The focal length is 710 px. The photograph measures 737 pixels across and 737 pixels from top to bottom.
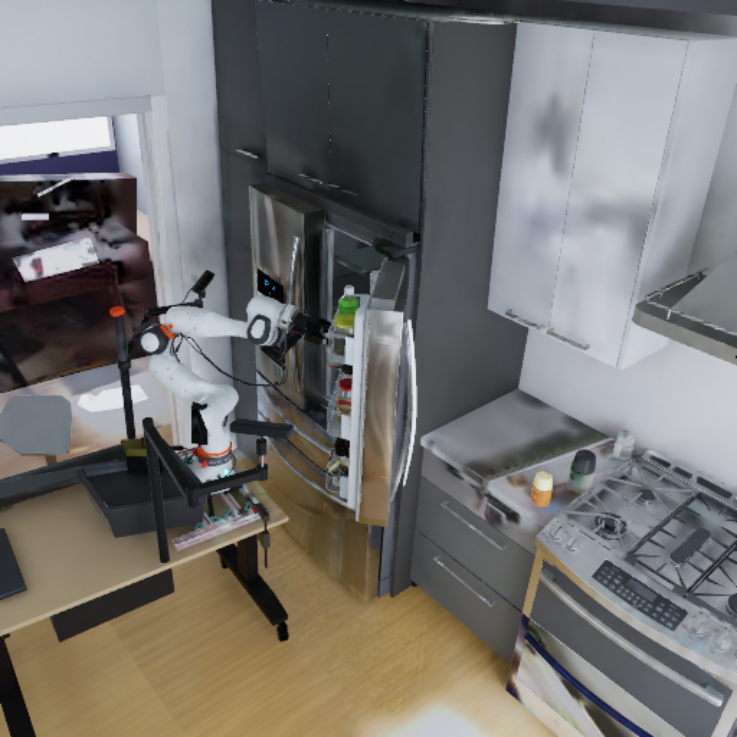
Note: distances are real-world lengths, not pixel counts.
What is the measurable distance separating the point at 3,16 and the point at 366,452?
2.031 metres

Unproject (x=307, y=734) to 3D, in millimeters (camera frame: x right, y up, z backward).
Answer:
(-238, -1426, -2773)

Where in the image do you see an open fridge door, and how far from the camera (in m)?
(362,484), 2.475 m

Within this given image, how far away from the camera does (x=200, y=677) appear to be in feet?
9.748

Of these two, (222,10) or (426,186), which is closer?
(426,186)

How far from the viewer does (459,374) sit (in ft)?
9.817

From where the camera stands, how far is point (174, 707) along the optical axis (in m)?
2.848

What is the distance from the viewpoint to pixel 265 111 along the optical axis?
293.8 centimetres

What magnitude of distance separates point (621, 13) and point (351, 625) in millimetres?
2693

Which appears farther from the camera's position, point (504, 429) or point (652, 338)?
point (504, 429)

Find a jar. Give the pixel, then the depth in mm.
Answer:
(585, 464), 2649 mm

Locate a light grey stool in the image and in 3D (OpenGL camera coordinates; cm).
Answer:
(51, 431), at (-148.9, -29.4, -334.1)

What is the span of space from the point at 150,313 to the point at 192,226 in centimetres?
60.9

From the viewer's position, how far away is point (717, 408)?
2.643 m

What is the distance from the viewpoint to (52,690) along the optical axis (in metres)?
2.889

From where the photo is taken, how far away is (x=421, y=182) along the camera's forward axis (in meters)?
2.396

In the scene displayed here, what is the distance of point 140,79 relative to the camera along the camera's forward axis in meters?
2.969

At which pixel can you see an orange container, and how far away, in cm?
(540, 493), 260.2 cm

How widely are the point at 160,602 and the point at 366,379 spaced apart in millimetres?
1722

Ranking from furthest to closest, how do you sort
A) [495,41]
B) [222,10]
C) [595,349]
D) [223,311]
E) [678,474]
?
[223,311] > [222,10] > [678,474] > [595,349] > [495,41]

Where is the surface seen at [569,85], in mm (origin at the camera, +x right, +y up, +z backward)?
(646, 910, -2291)
